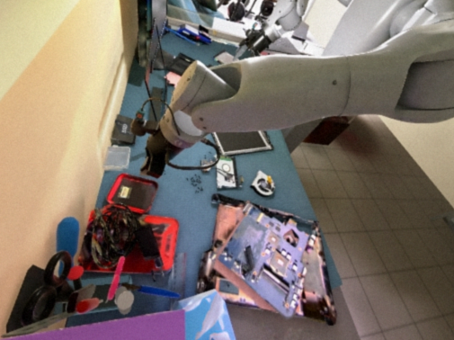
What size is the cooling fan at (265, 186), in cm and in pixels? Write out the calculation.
Real size ≈ 6.8 cm
Edges: (254, 180), (273, 191)
Apparent size = sqrt((273 - 254)^2 + (191 - 180)^2) = 22 px
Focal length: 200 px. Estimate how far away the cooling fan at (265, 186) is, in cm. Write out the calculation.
Distance from the camera = focal length * real size / apparent size = 200 * 6.8 / 22 = 61.8 cm
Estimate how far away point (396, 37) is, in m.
0.265
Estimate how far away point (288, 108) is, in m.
0.268
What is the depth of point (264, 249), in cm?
49.0
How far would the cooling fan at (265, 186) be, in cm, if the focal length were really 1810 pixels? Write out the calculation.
Distance from the camera = focal length * real size / apparent size = 1810 * 6.8 / 22 = 559.5 cm
